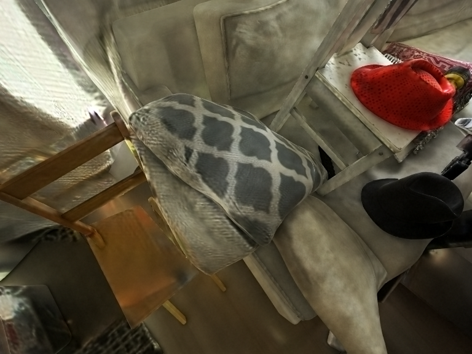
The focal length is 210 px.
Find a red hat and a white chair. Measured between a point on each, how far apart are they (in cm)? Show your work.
Red hat: at (415, 91), depth ≈ 45.7 cm
White chair: at (323, 89), depth ≈ 51.8 cm
Gap in the image plane ≈ 17.4 cm
Depth gap = 51.8 - 45.7 = 6.1 cm
Straight-line distance = √(gap in the image plane² + depth gap²) = √(17.4² + 6.1²) = 18.4 cm
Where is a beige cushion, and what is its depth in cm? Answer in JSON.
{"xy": [334, 284], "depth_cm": 38.3}
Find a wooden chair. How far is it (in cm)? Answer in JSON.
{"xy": [116, 241], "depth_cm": 67.9}
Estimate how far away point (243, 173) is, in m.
0.421
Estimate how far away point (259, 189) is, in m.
0.408
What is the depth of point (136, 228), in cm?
69.9
